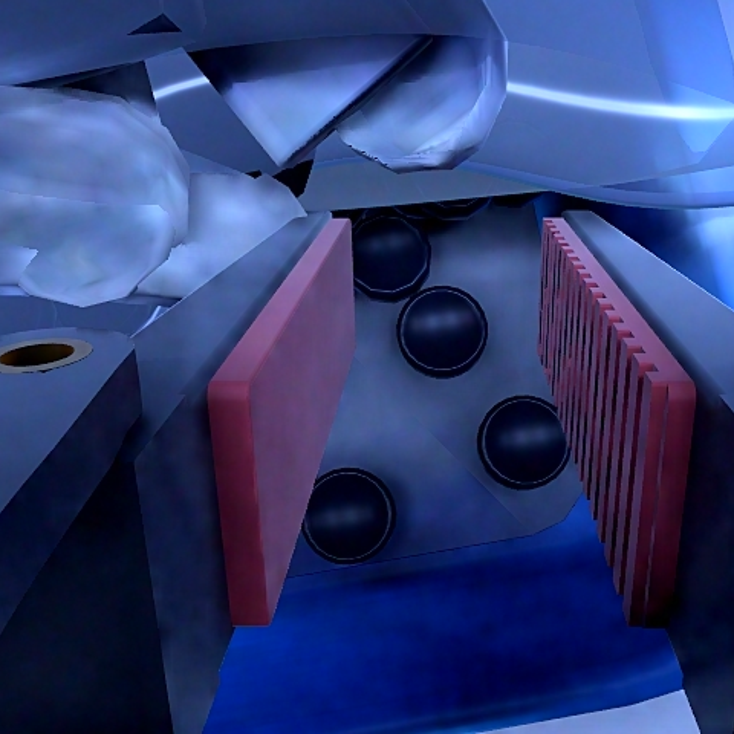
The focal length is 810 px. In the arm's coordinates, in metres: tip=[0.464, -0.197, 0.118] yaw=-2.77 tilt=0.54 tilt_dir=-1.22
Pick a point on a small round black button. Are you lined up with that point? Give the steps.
Small round black button: at (444, 343)
Spot straight below the gripper: (444, 321)
Gap right in the image ≈ -0.001 m
Gap up in the image ≈ -0.004 m
Image right, in the arm's axes = (cos(yaw), sin(yaw)) = (cos(-2.77), sin(-2.77)) = (-0.932, -0.363)
Image up, in the arm's axes = (-sin(yaw), cos(yaw)) = (0.363, -0.932)
Move = gap right * image right + gap up * image up = -0.001 * (-0.932, -0.363) + (-0.004) * (0.363, -0.932) = (-0.001, 0.004) m
New position = tip + move = (0.464, -0.197) + (-0.001, 0.004) = (0.463, -0.193) m
Distance to move = sqrt((-0.001)^2 + 0.004^2) = 0.004 m
Lined up (within 0.02 m)? 0.004 < 0.02, so yes
